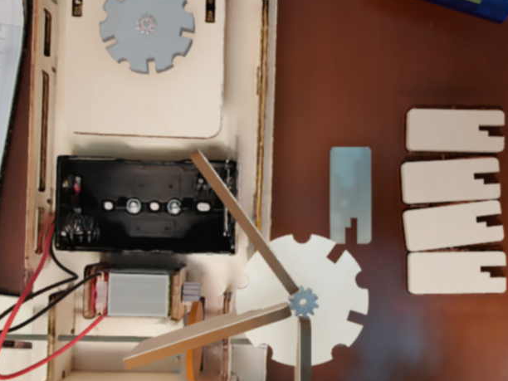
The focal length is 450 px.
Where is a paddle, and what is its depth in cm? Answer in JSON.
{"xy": [454, 229], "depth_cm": 16.2}
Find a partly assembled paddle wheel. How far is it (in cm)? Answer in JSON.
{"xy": [289, 302], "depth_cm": 9.6}
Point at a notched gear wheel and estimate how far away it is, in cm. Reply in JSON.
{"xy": [134, 19], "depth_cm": 13.5}
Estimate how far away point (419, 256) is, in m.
0.162
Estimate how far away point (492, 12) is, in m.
0.156
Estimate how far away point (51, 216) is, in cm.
15.9
